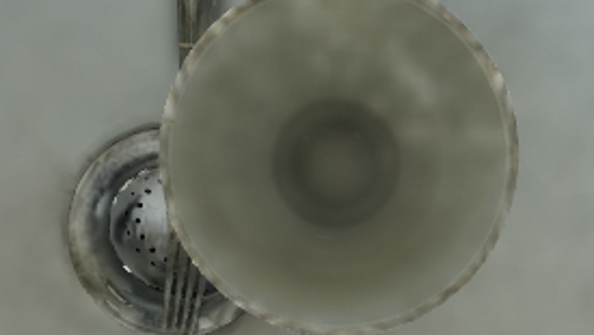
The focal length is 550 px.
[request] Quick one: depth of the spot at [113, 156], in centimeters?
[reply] Roughly 29.8 cm.
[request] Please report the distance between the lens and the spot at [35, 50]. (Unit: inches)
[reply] Roughly 11.8 in from the viewpoint.
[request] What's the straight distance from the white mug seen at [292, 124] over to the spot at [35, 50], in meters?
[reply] Best guess: 0.140 m.
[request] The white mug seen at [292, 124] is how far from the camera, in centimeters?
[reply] 28.1 cm from the camera.
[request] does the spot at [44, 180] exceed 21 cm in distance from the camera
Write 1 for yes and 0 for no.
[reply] 1
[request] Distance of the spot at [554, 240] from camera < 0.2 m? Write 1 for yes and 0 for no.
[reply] 0
